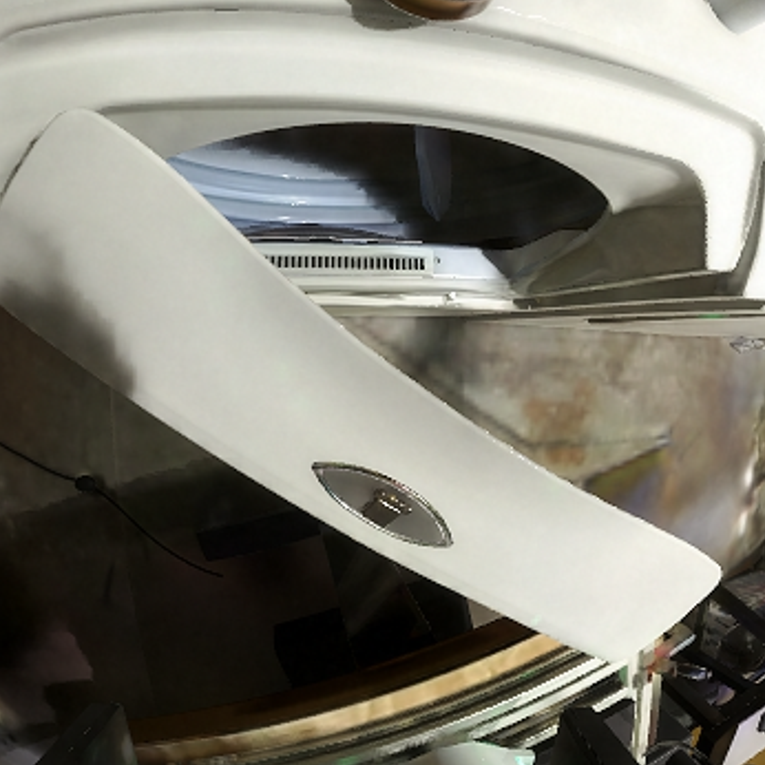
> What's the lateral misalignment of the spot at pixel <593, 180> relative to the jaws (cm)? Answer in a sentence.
To line the gripper up with the spot at pixel <593, 180>, it needs to move 18.9 centimetres right.
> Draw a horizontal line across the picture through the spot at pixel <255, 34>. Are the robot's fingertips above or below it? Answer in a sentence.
The robot's fingertips appear below the spot at pixel <255, 34> in the picture.
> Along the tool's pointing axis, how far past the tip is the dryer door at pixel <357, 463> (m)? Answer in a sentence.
The approach depth from the fingertips to the dryer door at pixel <357, 463> is about 0.165 metres.
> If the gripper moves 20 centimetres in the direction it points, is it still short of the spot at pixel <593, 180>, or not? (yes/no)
yes
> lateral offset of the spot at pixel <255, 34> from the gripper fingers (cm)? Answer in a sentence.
With respect to the gripper tips, the lateral displacement of the spot at pixel <255, 34> is 4.8 centimetres left.
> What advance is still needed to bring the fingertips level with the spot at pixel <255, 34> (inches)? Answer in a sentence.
The approach depth from the fingertips to the spot at pixel <255, 34> is about 4.5 inches.
